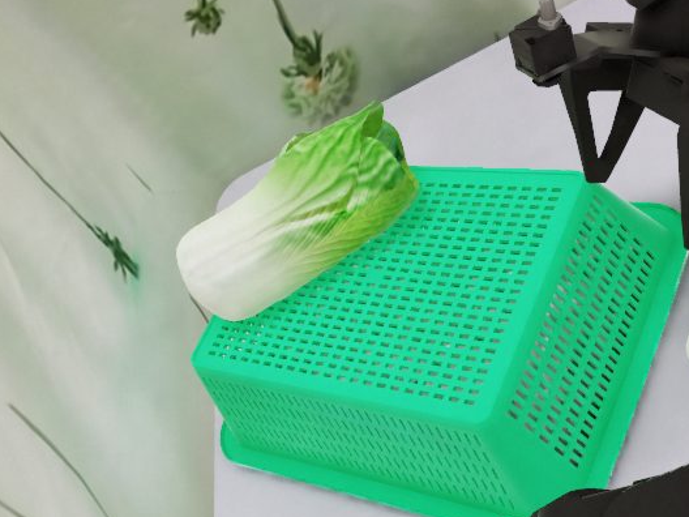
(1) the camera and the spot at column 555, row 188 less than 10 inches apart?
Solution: no
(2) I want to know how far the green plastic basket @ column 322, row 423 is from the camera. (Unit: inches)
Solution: The camera is 30.4 inches from the green plastic basket @ column 322, row 423.
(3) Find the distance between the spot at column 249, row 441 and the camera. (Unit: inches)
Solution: Roughly 34.4 inches.
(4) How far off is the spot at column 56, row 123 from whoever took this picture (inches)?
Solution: 36.0 inches from the camera.
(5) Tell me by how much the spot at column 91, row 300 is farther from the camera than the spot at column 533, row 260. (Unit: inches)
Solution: About 6.5 inches further away.
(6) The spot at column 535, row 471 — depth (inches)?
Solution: Roughly 26.7 inches from the viewpoint.
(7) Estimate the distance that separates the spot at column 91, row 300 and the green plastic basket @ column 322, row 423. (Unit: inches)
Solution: The distance is about 8.7 inches.
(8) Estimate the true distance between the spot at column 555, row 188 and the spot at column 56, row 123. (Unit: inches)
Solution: roughly 16.6 inches
